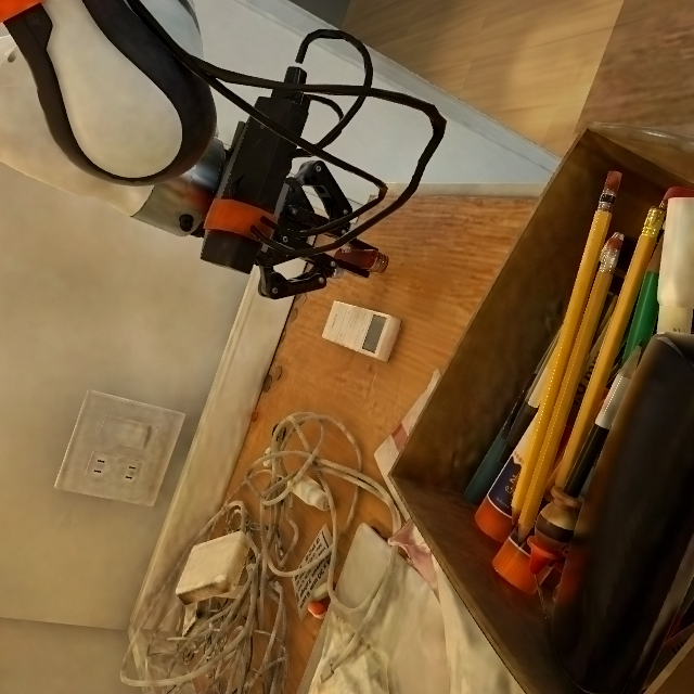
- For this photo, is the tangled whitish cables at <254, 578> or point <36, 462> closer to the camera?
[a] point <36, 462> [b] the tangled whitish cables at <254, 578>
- b
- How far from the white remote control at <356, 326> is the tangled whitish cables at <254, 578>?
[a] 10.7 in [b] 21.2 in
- a
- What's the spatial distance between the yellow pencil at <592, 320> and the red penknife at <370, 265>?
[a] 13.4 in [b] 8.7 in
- a
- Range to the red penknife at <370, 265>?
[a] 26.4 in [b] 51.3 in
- a
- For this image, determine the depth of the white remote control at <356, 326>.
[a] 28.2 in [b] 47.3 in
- a
